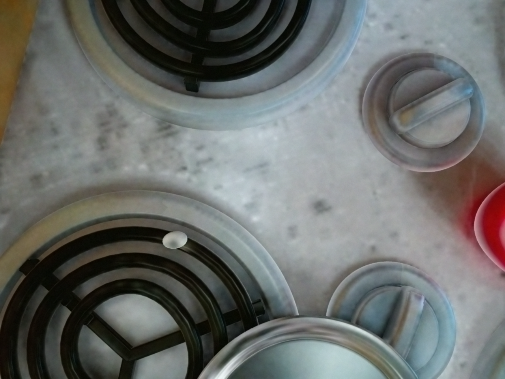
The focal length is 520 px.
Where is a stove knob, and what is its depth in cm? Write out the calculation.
Location: (418, 100)
Endpoints: (416, 146), (441, 69)
Span in pixels = sqrt((441 - 416)**2 + (146 - 69)**2) = 81 px
True span ~ 3.5 cm
Depth = focal length * true span / span in pixels = 520 * 3.5 / 81 = 22.5 cm
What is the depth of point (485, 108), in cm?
23.5
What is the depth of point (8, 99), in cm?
22.5
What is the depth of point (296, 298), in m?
0.220
